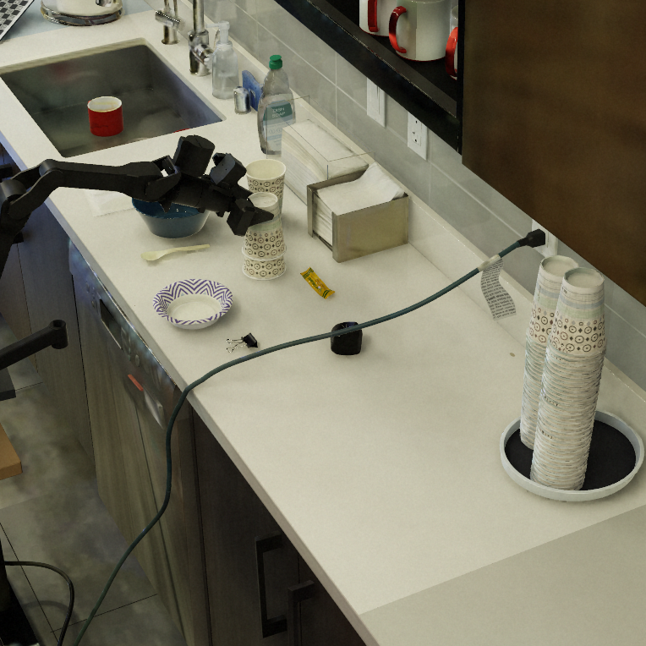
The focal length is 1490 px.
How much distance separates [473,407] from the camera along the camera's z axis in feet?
8.457

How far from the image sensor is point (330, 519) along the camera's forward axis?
2345mm

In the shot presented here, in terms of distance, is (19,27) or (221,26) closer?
(221,26)

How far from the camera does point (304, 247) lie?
303.4 centimetres

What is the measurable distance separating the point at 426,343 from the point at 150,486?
0.713m

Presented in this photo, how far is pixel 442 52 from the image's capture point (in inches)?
87.13

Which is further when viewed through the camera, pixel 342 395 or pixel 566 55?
pixel 342 395

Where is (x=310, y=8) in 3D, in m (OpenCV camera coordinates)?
(-0.020, -0.508, 2.399)

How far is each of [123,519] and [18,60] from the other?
1.250 metres

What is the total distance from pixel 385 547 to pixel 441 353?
0.527m

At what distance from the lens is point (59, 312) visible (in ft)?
11.594

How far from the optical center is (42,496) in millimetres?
3720

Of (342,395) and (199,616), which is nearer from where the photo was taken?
(342,395)

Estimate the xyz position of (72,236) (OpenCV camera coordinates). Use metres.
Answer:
(-0.529, -0.183, 3.135)

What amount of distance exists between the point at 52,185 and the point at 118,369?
53.3 cm

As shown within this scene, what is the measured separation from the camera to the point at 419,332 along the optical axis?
277.1 cm

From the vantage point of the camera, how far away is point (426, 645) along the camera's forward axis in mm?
2119
